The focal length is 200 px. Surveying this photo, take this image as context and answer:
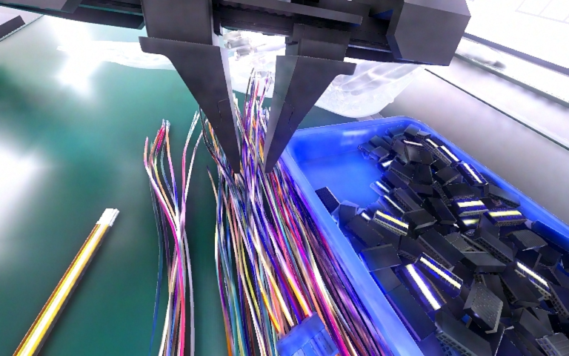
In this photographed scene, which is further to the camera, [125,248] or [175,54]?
[125,248]

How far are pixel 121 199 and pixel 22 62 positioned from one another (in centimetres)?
24.7

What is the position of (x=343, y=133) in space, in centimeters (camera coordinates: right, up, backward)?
(5.8, 4.4, -19.9)

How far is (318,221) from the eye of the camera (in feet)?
0.398

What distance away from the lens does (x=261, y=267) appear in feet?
0.371

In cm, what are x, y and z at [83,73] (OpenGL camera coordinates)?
(-23.1, 12.1, -23.3)

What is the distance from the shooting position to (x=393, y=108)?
34.2 cm

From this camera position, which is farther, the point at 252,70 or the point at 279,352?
the point at 252,70

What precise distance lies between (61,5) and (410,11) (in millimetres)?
121

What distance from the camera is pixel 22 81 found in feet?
0.665

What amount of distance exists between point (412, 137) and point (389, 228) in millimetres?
126

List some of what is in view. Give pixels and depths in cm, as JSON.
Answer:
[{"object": "black connector housing", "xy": [407, 153], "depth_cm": 20.1}, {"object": "wire harness", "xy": [318, 286], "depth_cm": 10.4}]

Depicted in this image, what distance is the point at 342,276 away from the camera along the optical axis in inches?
4.60

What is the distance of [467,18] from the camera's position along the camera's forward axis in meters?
0.086

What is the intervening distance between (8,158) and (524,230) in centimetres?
37.1

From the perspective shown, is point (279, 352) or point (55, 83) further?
point (55, 83)

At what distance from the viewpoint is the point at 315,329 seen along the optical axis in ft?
0.278

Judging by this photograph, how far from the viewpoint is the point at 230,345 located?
0.292 feet
